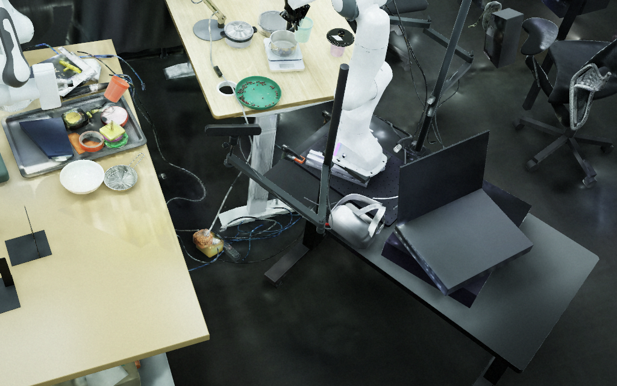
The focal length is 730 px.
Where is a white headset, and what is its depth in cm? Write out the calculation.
Pixel: (358, 221)
Opposite edges: (343, 237), (372, 199)
Size in pixels = √((372 − 343)² + (237 − 199)²) = 48 px
True size ≈ 17.7 cm
Depth = focal length × true size / size in pixels = 730 × 17.7 / 48 = 269.2 cm
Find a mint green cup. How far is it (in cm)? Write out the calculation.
Pixel: (305, 24)
Opposite edges: (299, 42), (306, 16)
Size in pixels = √((306 − 299)² + (42 − 16)²) = 27 px
True size ≈ 10.6 cm
Depth = focal length × true size / size in pixels = 730 × 10.6 / 27 = 286.6 cm
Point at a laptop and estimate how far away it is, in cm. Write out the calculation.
Pixel: (465, 249)
Opposite edges: (430, 154), (481, 276)
Size in pixels = √((481 − 430)² + (276 − 154)²) = 132 px
True size ≈ 44.2 cm
Depth = focal length × true size / size in pixels = 730 × 44.2 / 132 = 244.4 cm
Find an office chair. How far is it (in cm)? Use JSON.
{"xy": [594, 78], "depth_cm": 337.8}
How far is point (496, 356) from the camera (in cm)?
239.1
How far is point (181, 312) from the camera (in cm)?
234.8
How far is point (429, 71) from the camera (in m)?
4.416
